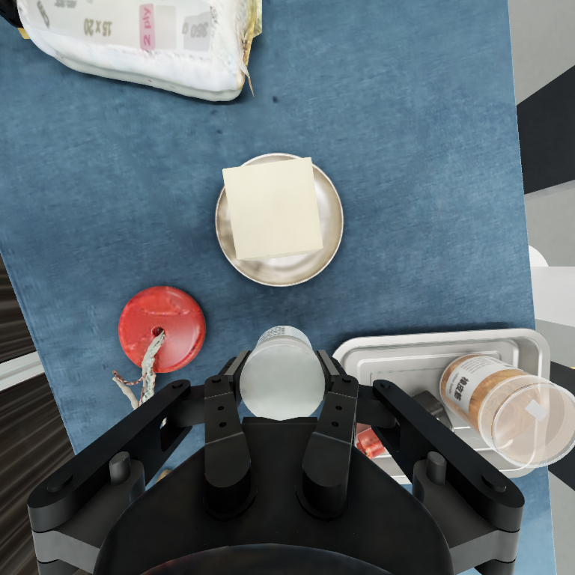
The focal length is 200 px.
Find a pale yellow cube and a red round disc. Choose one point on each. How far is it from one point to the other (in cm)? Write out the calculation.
Pale yellow cube: at (290, 221), depth ≈ 16.2 cm
Red round disc: at (157, 317), depth ≈ 22.5 cm
Difference across the image ≈ 16.8 cm
Depth difference = 22.5 − 16.2 = 6.3 cm
Distance = √(difference across the image² + depth difference²) = √(16.8² + 6.3²) = 17.9 cm
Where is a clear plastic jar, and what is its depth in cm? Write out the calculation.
Location: (473, 383)
Edge pixels: (454, 414), (498, 359)
Size in pixels = √((498 − 454)² + (414 − 359)²) = 70 px
Actual size ≈ 7.7 cm
Distance from the camera = focal length × actual size ÷ size in pixels = 200 × 7.7 ÷ 70 = 22.0 cm
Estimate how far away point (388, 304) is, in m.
0.243
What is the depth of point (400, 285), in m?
0.241
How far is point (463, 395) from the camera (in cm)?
21.6
